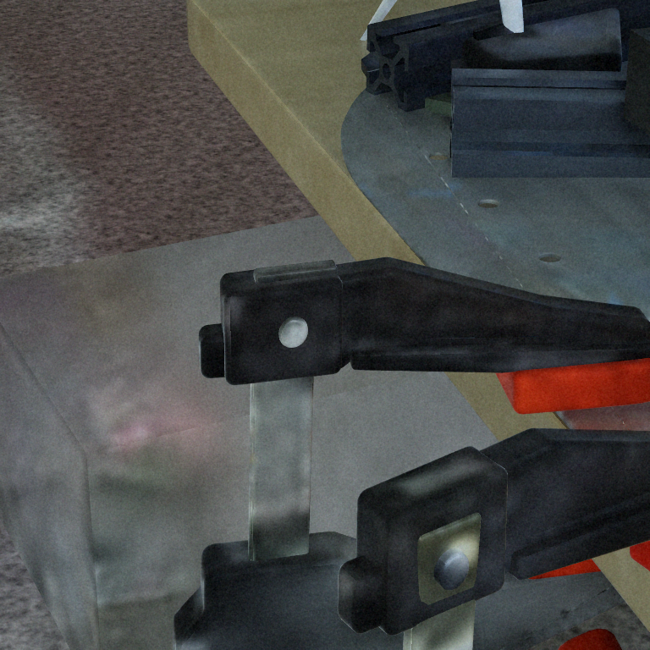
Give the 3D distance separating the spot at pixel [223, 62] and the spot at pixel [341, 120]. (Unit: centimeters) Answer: Roughly 10.0 cm.
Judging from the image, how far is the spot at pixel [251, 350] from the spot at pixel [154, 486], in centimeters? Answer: Roughly 94.2 cm.
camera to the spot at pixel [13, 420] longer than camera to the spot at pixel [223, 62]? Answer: Yes.
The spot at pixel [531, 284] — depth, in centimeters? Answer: Roughly 45.4 cm.
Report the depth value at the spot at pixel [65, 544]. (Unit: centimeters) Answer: Roughly 139.4 cm.
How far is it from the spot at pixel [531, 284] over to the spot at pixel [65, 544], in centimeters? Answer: Roughly 99.4 cm.
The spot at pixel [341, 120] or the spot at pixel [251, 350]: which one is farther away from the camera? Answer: The spot at pixel [341, 120].
